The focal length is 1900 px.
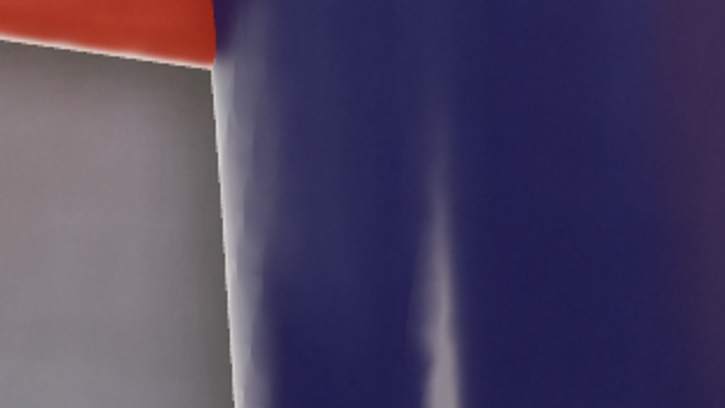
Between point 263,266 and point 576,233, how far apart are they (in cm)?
1.2

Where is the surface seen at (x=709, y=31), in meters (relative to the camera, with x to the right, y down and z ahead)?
(0.011, -0.006, 0.063)

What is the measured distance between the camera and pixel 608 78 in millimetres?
63

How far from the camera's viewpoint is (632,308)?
6.5cm

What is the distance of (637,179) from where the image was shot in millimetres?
64

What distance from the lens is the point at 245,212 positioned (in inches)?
2.71

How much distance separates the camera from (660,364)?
6.5 centimetres

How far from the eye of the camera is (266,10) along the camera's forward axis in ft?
0.215

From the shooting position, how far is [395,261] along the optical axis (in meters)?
0.065

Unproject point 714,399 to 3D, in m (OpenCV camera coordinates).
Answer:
(0.012, 0.007, 0.066)

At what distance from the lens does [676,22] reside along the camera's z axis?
6.3cm

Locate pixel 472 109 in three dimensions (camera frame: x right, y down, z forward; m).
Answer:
(0.004, -0.003, 0.063)

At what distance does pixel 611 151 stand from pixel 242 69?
1.3cm

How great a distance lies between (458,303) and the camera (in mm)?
64
